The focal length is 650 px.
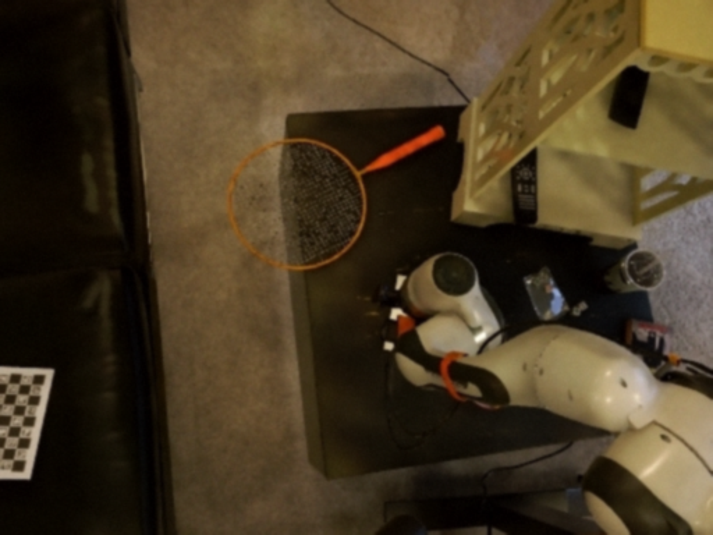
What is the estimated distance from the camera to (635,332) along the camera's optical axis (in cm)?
146.9

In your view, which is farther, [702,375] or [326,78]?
[326,78]

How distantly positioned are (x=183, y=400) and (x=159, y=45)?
3.297ft

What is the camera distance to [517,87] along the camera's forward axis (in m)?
1.226

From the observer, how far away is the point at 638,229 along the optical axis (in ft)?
4.771

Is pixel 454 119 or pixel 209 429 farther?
pixel 209 429

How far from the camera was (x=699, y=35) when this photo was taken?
77.8 centimetres

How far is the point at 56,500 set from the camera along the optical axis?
4.054ft

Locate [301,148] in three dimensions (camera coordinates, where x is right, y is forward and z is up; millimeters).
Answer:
(-123, 1452, 266)

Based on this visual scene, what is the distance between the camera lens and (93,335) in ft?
4.295

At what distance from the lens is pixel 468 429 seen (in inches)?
54.55

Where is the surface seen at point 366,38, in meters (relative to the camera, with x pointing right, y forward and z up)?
(0.032, 1.980, 0.698)

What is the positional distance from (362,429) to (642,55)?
0.874 m

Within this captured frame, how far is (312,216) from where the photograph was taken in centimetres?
142.4

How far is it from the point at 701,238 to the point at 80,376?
181.3cm

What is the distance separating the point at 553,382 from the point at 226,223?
1.211 m

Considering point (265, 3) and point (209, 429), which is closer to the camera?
point (209, 429)
